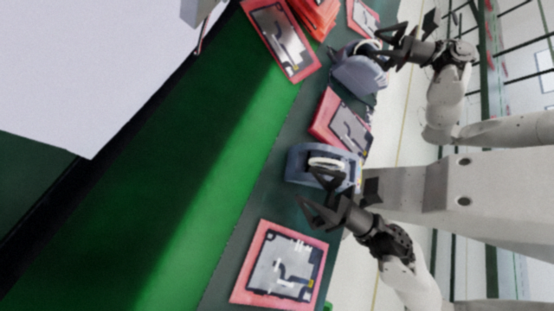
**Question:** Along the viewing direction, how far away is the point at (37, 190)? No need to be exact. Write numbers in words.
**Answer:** twenty-nine centimetres

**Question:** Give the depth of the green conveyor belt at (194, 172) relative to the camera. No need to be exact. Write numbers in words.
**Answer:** forty-two centimetres

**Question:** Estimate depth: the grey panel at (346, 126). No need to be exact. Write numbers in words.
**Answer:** sixty-six centimetres

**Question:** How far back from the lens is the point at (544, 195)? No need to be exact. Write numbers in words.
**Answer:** thirty-six centimetres

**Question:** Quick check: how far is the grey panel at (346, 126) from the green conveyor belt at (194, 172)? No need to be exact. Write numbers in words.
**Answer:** fifty-five centimetres

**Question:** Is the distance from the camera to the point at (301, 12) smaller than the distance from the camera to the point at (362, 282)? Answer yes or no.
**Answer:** yes

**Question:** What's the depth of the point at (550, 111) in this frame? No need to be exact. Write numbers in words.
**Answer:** fifty centimetres

